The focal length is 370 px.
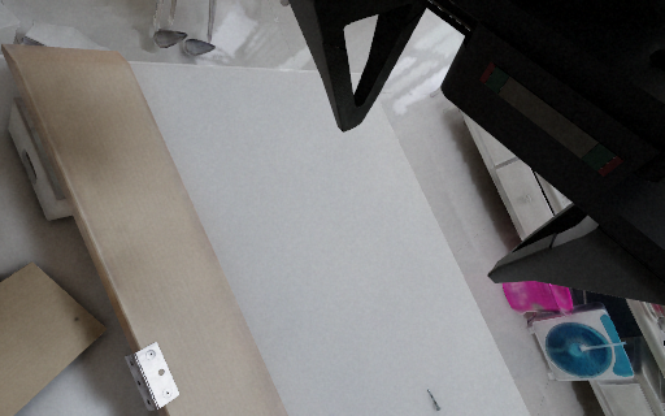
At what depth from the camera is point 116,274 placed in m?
0.252

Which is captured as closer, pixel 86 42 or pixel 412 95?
pixel 86 42

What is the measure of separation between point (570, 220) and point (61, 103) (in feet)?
1.061

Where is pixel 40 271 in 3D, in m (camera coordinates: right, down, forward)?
(-0.212, 0.046, 0.266)

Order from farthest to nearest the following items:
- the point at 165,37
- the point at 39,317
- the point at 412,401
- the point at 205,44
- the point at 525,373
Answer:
the point at 525,373
the point at 205,44
the point at 165,37
the point at 412,401
the point at 39,317

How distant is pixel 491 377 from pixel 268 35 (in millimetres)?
1206

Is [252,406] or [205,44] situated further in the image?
[205,44]

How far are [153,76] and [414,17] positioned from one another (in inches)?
13.47

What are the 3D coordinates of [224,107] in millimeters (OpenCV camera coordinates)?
(-134, -124, 453)

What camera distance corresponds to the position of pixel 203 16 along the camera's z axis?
1.096m

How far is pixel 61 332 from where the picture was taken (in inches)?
10.33

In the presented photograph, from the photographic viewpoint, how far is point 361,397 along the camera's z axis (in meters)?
0.441

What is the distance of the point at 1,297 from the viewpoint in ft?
0.812

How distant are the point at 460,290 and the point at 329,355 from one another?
0.356 meters

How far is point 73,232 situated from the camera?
299 mm

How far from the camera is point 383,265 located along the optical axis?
558 mm

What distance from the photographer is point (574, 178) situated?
7.9 centimetres

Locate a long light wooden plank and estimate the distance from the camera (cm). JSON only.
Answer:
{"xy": [156, 239], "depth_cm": 27.9}
